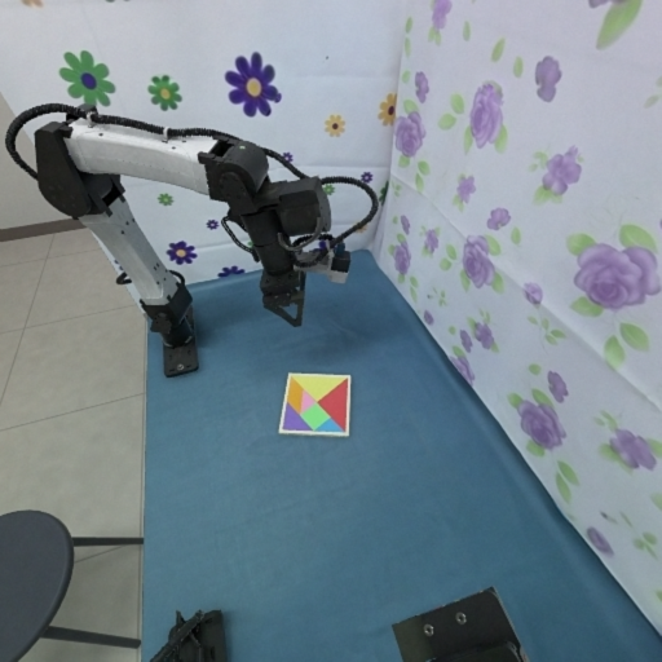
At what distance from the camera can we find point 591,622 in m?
0.482

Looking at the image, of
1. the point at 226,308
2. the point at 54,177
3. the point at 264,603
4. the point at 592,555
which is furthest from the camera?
the point at 226,308

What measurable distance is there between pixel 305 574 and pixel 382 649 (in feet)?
0.442

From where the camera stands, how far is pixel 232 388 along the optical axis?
0.721m

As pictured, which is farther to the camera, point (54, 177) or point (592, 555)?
point (592, 555)

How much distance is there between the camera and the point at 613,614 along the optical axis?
1.597 ft

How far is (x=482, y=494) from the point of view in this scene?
588 millimetres

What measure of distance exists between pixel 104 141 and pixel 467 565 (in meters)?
0.776

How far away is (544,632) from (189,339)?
0.786m

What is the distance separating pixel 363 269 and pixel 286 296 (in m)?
0.469

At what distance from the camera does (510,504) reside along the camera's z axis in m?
0.578

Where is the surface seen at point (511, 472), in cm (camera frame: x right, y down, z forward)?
(32.0, 25.1, 61.2)

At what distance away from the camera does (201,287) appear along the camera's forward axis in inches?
36.11

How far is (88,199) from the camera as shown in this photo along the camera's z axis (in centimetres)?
48.7

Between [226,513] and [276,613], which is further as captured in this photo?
[226,513]

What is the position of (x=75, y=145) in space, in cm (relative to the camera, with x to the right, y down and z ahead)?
(-32.0, -23.3, 43.3)

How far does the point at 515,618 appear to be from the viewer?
48.4 centimetres
